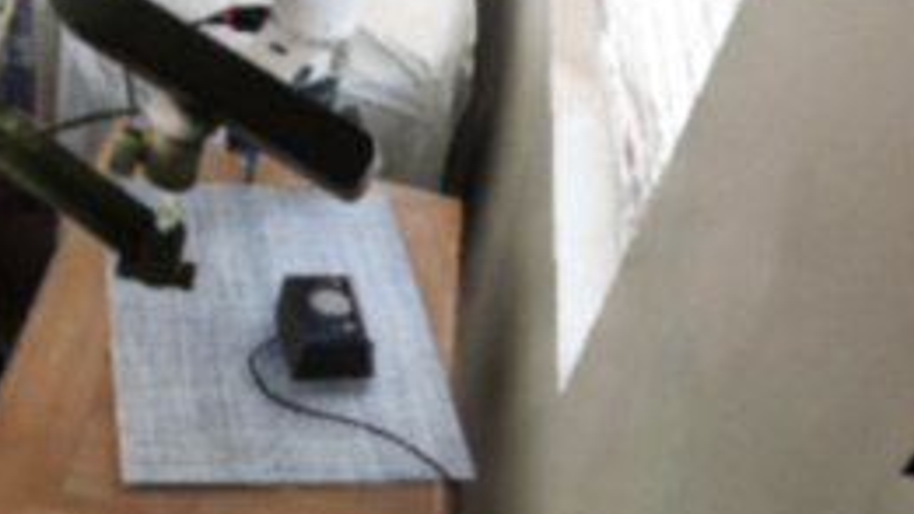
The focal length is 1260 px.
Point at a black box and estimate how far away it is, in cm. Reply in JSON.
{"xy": [320, 319], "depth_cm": 121.3}
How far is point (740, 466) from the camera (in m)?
0.690
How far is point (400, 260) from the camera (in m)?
1.407
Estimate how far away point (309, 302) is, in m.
1.223
